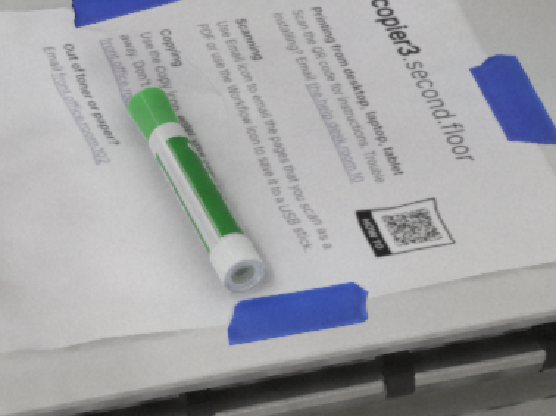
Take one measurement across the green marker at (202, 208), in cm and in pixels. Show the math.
True size ≈ 1.7 cm
Edge pixels: (187, 217), (223, 197)
Size in pixels = √((223 - 187)² + (217 - 197)²) = 41 px
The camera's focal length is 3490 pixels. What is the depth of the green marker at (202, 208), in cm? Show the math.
Distance from the camera = focal length · true size / size in pixels = 3490 · 1.7 / 41 = 144.7 cm
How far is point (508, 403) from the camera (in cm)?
147.8
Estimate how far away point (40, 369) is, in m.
1.385
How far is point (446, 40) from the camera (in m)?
1.558
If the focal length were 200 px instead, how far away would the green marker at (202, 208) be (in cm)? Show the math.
Distance from the camera = focal length · true size / size in pixels = 200 · 1.7 / 41 = 8.3 cm
